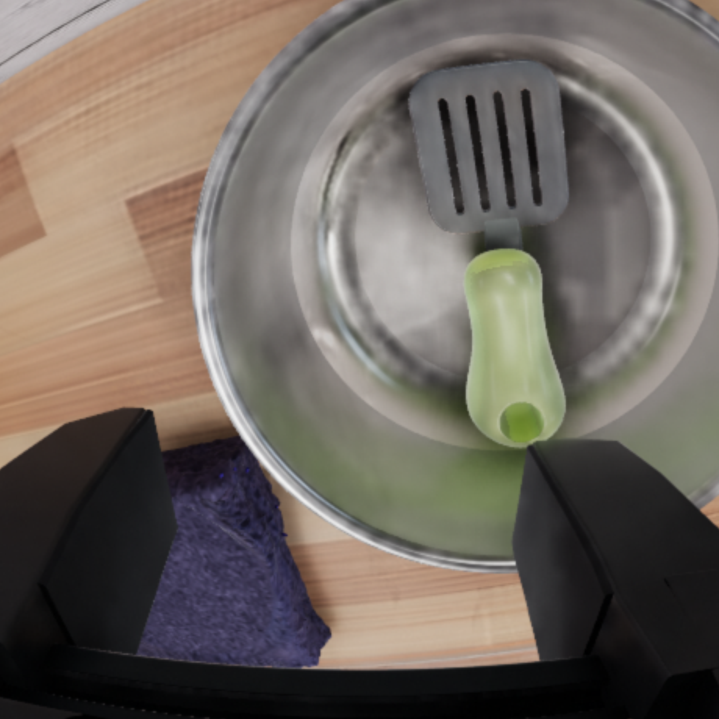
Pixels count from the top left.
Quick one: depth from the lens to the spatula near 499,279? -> about 12.6 centimetres
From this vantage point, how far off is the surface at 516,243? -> about 13.6 centimetres
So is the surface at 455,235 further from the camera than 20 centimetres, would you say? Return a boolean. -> false
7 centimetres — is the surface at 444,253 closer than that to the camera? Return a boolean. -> false
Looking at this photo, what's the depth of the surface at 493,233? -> about 13.6 centimetres
